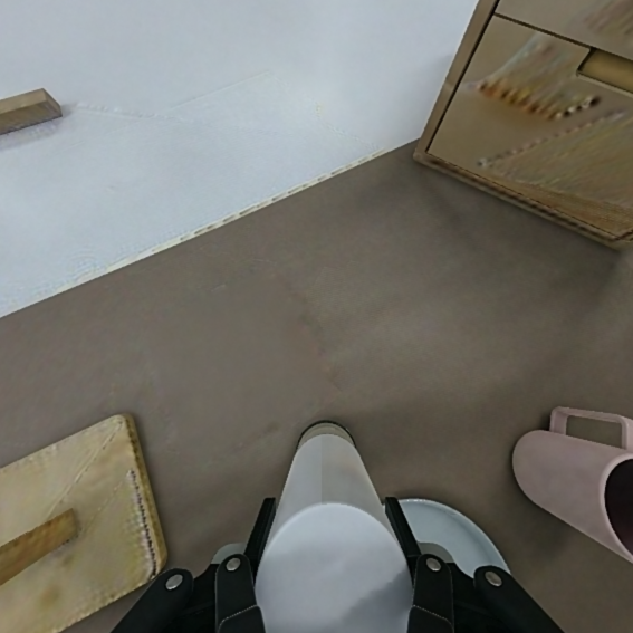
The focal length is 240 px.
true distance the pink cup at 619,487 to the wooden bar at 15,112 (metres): 0.918
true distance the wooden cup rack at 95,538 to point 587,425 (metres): 0.551
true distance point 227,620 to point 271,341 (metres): 0.249
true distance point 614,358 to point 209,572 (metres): 0.472
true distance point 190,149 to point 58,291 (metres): 0.282
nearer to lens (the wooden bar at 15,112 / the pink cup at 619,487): pink cup
